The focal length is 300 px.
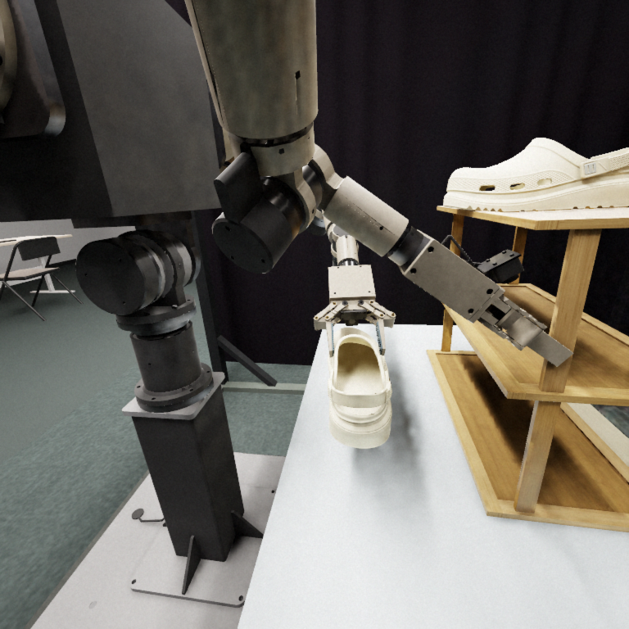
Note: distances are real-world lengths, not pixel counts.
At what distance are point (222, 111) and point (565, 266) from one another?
330mm

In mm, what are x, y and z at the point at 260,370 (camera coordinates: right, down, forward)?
(-317, 327, 1774)

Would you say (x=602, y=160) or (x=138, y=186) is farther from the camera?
(x=602, y=160)

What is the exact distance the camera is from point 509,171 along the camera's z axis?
17.17 inches

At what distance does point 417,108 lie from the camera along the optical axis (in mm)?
1436

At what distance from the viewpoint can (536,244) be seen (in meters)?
1.579

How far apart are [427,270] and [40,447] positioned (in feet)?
6.367

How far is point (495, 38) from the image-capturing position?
1.318 meters

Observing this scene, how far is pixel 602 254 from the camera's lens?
155.0cm

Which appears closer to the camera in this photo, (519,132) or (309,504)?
(309,504)

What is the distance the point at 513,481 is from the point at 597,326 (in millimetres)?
283

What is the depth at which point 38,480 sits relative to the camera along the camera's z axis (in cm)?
126.6

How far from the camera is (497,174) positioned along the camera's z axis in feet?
1.439

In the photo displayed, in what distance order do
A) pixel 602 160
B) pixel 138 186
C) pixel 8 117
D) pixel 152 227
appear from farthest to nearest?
pixel 152 227 → pixel 602 160 → pixel 138 186 → pixel 8 117

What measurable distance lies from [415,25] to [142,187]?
1.599 meters

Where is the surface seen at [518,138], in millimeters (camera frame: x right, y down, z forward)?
(960, -832, 1437)

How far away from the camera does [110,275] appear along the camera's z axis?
42.4 cm
